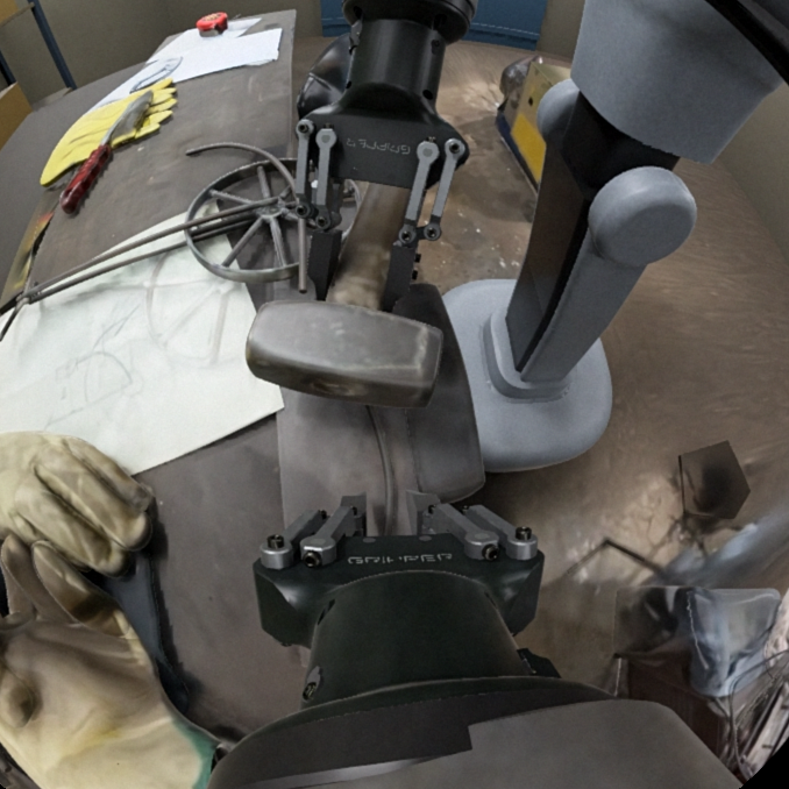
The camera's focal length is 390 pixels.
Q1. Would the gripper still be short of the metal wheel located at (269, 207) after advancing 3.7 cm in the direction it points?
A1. yes

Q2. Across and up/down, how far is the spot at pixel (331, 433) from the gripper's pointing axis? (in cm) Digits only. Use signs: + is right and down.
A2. (-3.5, -3.2)

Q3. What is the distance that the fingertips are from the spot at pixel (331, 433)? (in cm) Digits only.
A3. 5.4

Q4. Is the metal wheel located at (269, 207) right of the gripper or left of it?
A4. left

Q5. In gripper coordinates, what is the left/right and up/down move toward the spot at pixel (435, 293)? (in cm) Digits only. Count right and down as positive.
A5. (4.4, -13.6)

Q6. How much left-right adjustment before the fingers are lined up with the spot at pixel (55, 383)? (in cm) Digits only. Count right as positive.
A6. -28.7

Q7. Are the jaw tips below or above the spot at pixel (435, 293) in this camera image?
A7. below

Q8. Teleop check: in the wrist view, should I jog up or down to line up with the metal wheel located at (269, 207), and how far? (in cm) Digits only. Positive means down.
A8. -21.4

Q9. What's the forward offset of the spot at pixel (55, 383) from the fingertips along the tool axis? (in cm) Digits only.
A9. 4.0

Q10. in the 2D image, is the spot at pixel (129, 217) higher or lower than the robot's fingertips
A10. higher

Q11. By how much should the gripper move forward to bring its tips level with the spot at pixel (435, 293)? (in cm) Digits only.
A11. 7.9

